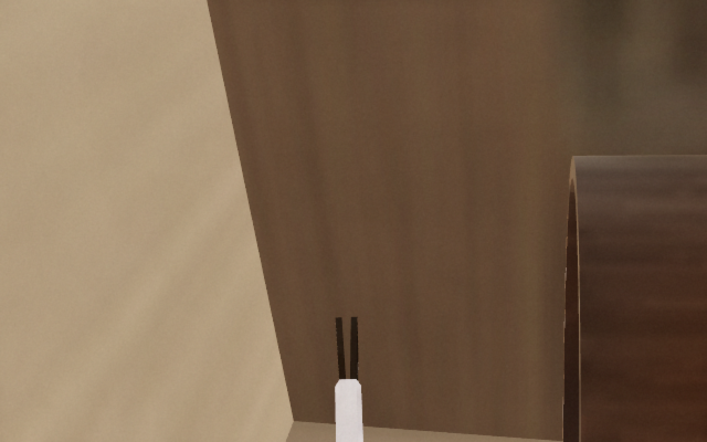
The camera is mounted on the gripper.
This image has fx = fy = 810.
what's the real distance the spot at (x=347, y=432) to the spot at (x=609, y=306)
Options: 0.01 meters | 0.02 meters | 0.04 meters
0.04 meters
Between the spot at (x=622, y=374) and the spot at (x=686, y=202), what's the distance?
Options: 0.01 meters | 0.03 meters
0.03 meters
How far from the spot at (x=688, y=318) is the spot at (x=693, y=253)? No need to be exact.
0.01 meters
